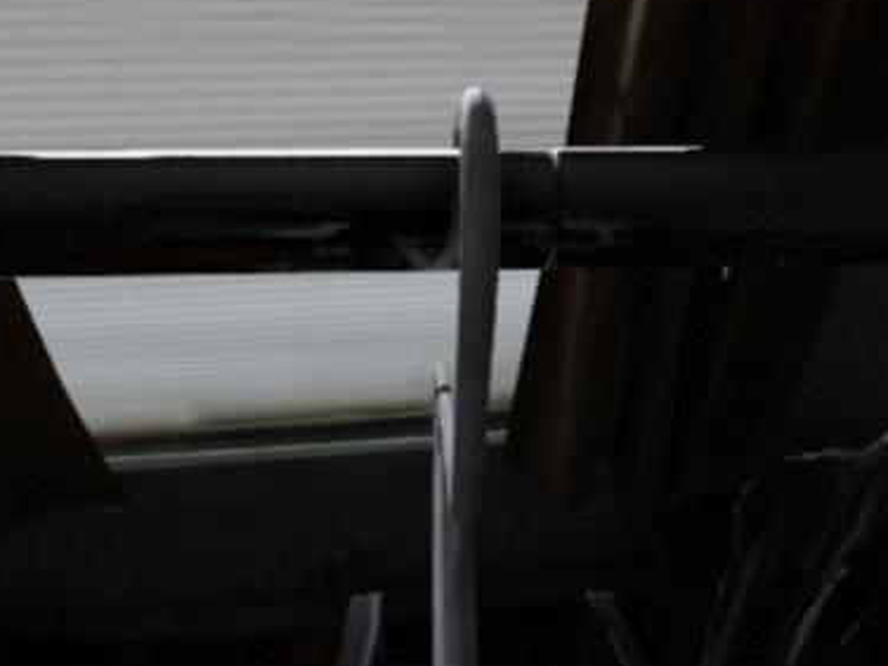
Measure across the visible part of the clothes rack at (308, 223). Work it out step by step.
Physical size ~ 2.3 cm
Edge pixels: (64, 151), (65, 275)
Apparent size = sqrt((65 - 64)**2 + (275 - 151)**2) = 124 px
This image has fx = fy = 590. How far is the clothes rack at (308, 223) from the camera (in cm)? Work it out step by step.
Distance = focal length * physical size / apparent size = 590 * 2.3 / 124 = 10.9 cm
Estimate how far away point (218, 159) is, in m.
0.11
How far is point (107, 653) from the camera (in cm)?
168.7
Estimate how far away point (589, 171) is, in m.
0.11
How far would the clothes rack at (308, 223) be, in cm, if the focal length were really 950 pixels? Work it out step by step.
Distance = focal length * physical size / apparent size = 950 * 2.3 / 124 = 17.6 cm
